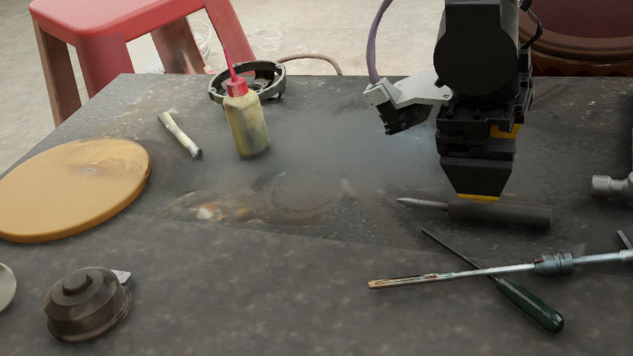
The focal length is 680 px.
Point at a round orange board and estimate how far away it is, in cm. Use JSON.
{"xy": [65, 198], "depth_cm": 79.8}
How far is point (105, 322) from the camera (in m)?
0.623
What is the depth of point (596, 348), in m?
0.520
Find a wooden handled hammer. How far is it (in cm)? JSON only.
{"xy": [599, 184], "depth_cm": 63.8}
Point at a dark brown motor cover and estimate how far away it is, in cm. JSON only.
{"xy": [100, 295], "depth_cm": 62.1}
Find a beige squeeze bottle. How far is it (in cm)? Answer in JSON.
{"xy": [253, 137], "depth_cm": 80.7}
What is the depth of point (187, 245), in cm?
70.9
